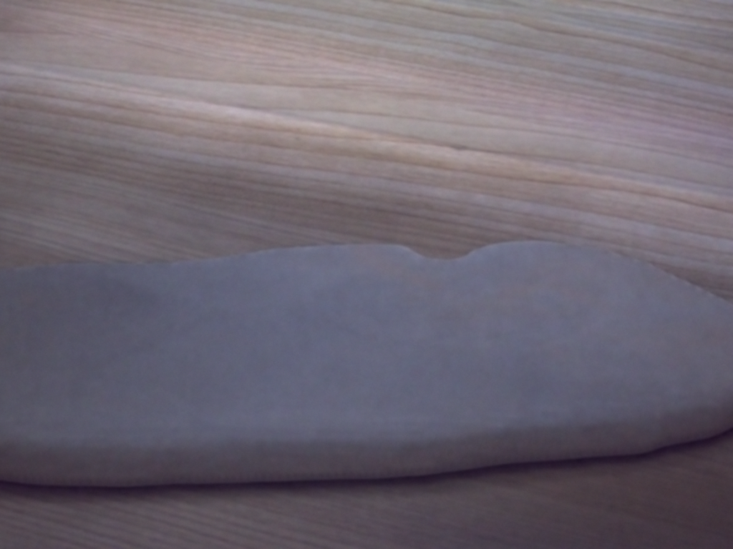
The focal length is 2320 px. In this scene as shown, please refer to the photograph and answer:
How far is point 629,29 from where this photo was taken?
0.675 meters

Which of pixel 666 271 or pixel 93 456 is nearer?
pixel 93 456

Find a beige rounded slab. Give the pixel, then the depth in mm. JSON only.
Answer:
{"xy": [235, 340], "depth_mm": 468}

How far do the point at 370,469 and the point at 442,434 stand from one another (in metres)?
0.015

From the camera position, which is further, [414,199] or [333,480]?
[414,199]

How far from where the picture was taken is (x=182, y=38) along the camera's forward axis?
644mm

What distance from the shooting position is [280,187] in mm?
560

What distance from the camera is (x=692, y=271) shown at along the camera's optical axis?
21.04 inches

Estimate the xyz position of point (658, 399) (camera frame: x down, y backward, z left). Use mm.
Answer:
(25, -460, -58)

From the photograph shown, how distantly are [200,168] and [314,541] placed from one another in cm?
16.5

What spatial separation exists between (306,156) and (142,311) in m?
0.113

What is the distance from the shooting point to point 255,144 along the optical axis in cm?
58.2

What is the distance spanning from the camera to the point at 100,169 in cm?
56.2

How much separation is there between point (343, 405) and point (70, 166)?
14.3 centimetres

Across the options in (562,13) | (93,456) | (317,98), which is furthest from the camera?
(562,13)

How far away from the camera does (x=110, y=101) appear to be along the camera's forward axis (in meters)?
0.601

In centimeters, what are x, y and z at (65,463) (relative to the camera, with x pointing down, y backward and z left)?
(3.5, -43.0, 5.6)

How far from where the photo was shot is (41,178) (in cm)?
55.6
